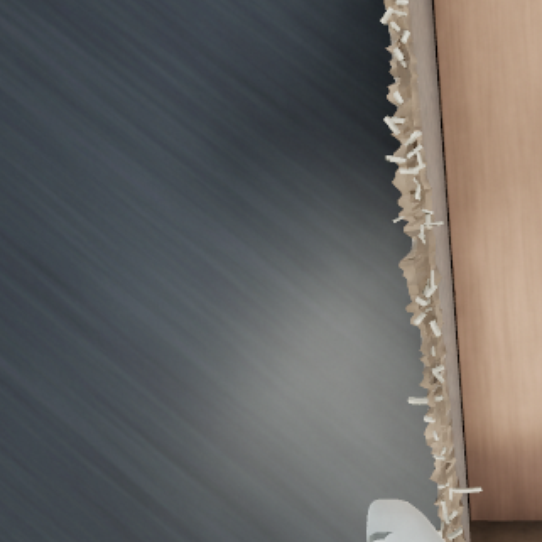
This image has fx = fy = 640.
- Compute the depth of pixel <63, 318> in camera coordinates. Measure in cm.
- 17.8 cm.
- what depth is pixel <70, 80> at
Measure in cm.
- 16.4 cm.
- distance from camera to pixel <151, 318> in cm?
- 17.1 cm.
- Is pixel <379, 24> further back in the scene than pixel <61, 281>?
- No.
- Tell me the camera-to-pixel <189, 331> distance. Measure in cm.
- 16.8 cm.
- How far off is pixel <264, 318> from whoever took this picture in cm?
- 16.2 cm.
